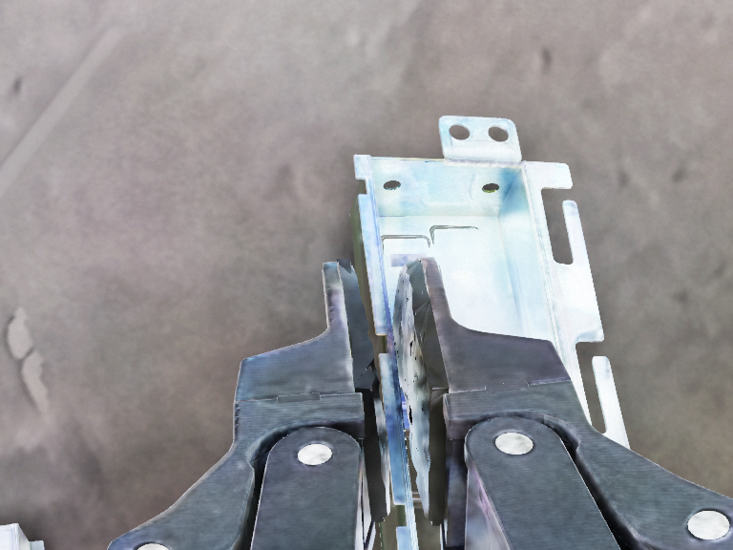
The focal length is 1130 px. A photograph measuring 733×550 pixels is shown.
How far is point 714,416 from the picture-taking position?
20.3cm

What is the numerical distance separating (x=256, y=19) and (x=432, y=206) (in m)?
0.055

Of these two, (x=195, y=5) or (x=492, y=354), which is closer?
(x=492, y=354)

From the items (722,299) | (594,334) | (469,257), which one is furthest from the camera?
(722,299)

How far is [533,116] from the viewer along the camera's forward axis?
8.64 inches

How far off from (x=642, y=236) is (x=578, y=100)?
30mm

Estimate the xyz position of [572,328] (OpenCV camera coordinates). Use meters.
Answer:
(0.030, 0.008, 0.169)

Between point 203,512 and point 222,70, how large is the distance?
11.8 centimetres

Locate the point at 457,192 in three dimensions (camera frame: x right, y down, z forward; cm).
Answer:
(1.5, -1.4, 18.9)

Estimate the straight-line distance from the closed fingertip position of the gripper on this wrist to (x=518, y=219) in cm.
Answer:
3.1

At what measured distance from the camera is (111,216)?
0.196m

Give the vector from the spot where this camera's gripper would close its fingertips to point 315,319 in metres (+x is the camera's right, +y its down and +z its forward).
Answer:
(-0.011, 0.003, 0.028)

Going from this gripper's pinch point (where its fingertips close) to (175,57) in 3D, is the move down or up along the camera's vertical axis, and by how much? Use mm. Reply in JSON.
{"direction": "up", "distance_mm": 45}

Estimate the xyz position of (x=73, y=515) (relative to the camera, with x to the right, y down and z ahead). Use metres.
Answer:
(-0.046, 0.038, 0.177)

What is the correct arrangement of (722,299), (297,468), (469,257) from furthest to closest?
(722,299), (469,257), (297,468)

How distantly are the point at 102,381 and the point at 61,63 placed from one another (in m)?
0.061

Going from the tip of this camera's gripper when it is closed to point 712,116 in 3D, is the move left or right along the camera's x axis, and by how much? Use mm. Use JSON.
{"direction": "right", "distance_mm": 66}

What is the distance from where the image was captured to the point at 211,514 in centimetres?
11.0

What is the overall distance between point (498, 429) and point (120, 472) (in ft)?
0.267

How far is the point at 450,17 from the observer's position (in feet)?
0.736

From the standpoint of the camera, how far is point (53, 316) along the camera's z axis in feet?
0.616

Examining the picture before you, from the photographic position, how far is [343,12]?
0.220m

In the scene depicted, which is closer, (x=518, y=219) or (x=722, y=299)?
(x=518, y=219)

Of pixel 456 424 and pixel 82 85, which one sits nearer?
pixel 456 424

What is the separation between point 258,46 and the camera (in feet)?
0.702

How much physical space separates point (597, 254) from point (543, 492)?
0.106 m

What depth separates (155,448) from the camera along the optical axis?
0.183 m
